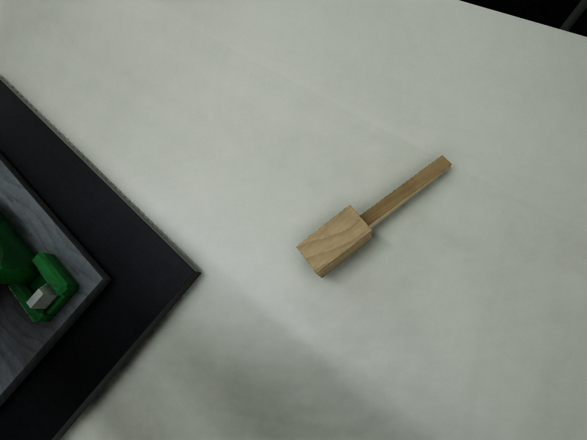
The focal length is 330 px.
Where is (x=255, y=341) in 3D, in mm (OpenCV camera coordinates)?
(-17, 53, 147)

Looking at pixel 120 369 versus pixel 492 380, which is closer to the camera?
pixel 492 380

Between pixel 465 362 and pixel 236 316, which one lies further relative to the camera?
pixel 236 316

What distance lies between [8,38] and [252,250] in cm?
25.1

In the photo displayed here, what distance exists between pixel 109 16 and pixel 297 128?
16.4 centimetres

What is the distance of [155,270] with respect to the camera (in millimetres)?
158

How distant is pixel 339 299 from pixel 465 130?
0.10 m

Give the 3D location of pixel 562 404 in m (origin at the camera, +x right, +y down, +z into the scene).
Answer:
(0.096, 0.066, 0.119)

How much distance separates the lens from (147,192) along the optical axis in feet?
0.59

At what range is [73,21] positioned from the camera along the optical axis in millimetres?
231

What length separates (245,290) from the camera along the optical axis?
15.4 cm

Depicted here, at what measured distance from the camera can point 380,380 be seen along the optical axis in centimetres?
13.3

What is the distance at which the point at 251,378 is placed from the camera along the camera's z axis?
14.3 centimetres

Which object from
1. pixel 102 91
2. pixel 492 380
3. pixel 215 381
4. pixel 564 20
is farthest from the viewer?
pixel 564 20

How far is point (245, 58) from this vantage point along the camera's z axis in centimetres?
19.1

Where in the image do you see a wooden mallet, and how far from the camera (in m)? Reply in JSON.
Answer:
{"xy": [331, 238], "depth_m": 0.134}

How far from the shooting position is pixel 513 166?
145 mm

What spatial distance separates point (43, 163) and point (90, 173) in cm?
3.4
